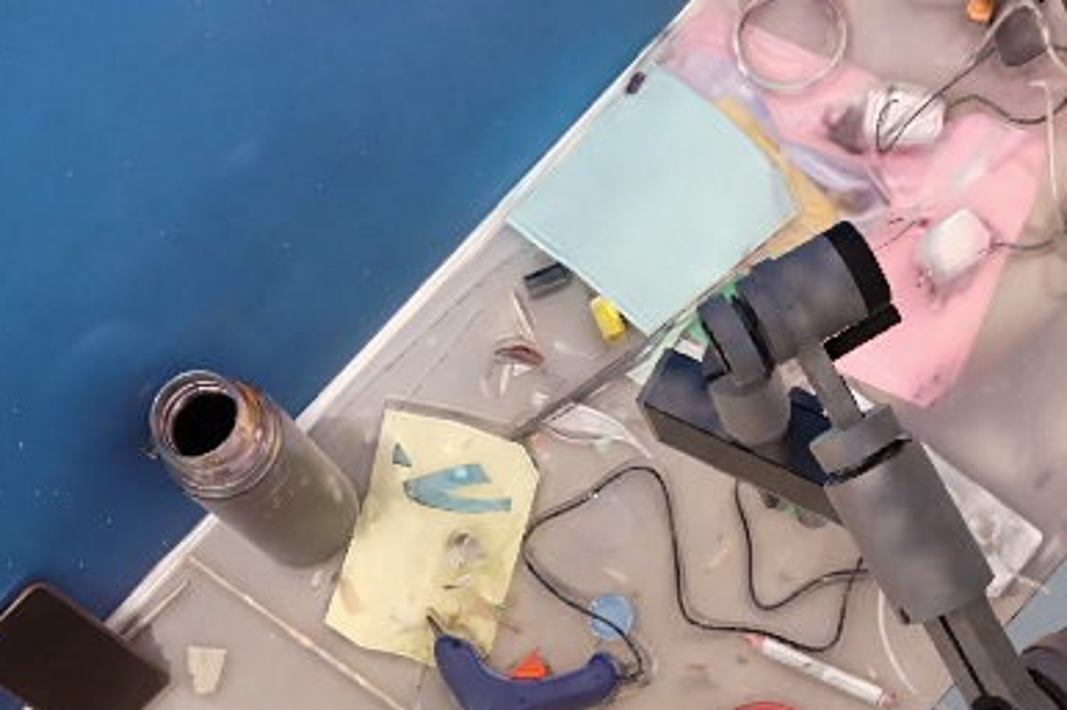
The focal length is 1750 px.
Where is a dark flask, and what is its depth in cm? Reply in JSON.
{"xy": [297, 529], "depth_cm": 124.3}
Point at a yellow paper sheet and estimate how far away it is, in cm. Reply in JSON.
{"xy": [385, 540], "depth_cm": 132.7}
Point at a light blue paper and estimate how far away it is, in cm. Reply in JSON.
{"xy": [648, 180], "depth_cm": 136.2}
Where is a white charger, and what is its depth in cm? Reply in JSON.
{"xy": [968, 236], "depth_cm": 129.1}
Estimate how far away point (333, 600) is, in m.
1.31
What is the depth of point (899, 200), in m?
1.34
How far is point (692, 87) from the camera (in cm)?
138.9
